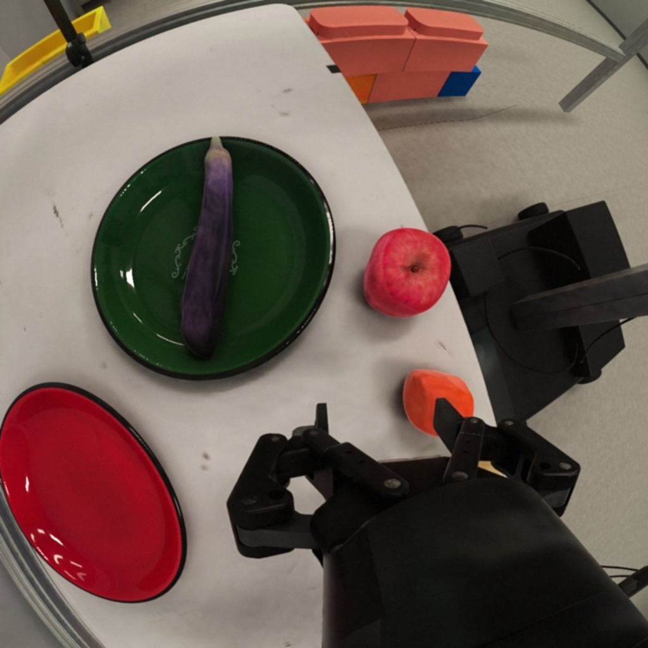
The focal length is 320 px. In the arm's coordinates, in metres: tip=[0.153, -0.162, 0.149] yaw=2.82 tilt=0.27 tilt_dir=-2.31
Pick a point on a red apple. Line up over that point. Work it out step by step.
Red apple: at (406, 255)
Where the gripper would land: (356, 396)
Offset right in the image ≈ 0.029 m
Offset up in the image ≈ 0.109 m
Image right, in the arm's axes = (cos(yaw), sin(yaw)) = (cos(2.82), sin(2.82)) = (-0.949, 0.316)
Image up, in the arm's axes = (-sin(yaw), cos(yaw)) = (-0.316, -0.949)
Move = offset right × image right + offset up × image up = 0.029 × (-0.949, 0.316) + 0.109 × (-0.316, -0.949) = (-0.062, -0.094) m
New position = tip + move = (0.153, -0.162) + (-0.062, -0.094) = (0.091, -0.256) m
Distance to move = √((-0.062)² + (-0.094)²) = 0.113 m
Lined up to begin with (within 0.02 m)? 0.113 ≥ 0.02, so no
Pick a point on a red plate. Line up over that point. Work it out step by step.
Red plate: at (76, 518)
Where the gripper would land: (356, 396)
Offset right in the image ≈ -0.306 m
Offset up in the image ≈ -0.147 m
Image right, in the arm's axes = (cos(yaw), sin(yaw)) = (cos(2.82), sin(2.82)) = (-0.949, 0.316)
Image up, in the arm's axes = (-sin(yaw), cos(yaw)) = (-0.316, -0.949)
Move = offset right × image right + offset up × image up = -0.306 × (-0.949, 0.316) + (-0.147) × (-0.316, -0.949) = (0.337, 0.043) m
New position = tip + move = (0.153, -0.162) + (0.337, 0.043) = (0.490, -0.119) m
Distance to move = √(0.337² + 0.043²) = 0.340 m
Lined up to begin with (within 0.02 m)? 0.340 ≥ 0.02, so no
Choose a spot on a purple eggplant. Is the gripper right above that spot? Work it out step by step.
Purple eggplant: at (200, 326)
Where the gripper would land: (356, 396)
Offset right in the image ≈ -0.128 m
Offset up in the image ≈ 0.061 m
Image right, in the arm's axes = (cos(yaw), sin(yaw)) = (cos(2.82), sin(2.82)) = (-0.949, 0.316)
Image up, in the arm's axes = (-sin(yaw), cos(yaw)) = (-0.316, -0.949)
Move = offset right × image right + offset up × image up = -0.128 × (-0.949, 0.316) + 0.061 × (-0.316, -0.949) = (0.102, -0.098) m
New position = tip + move = (0.153, -0.162) + (0.102, -0.098) = (0.255, -0.260) m
Distance to move = √(0.102² + (-0.098)²) = 0.141 m
Lined up (within 0.02 m)? 0.141 ≥ 0.02, so no
